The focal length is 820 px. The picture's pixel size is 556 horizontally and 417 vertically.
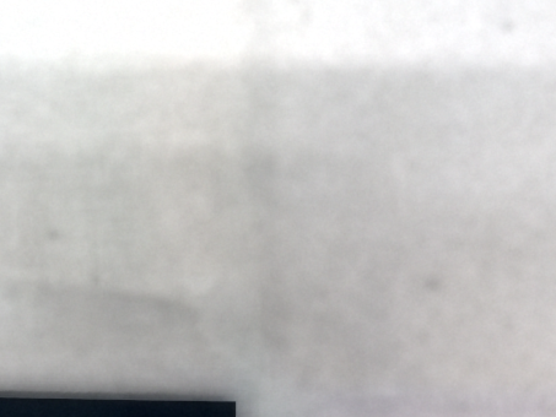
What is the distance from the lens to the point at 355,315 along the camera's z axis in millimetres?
105

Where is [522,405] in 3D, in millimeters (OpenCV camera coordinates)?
(29, 24, 107)

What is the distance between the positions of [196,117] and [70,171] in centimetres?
1.7

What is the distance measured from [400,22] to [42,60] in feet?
0.15

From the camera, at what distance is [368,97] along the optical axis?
0.10 meters

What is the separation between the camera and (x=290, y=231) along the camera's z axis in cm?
10.4

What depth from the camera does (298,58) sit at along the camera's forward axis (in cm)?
10.3

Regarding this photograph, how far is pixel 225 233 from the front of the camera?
0.10 m

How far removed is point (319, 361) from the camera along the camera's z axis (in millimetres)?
104

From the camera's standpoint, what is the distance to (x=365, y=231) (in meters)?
0.10

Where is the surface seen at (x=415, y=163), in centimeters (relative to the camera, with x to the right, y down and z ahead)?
(1.7, -0.6, 10.5)

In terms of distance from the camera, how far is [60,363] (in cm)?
10.2

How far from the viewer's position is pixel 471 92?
0.10 meters

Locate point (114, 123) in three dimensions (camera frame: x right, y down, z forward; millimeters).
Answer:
(-20, -11, 101)
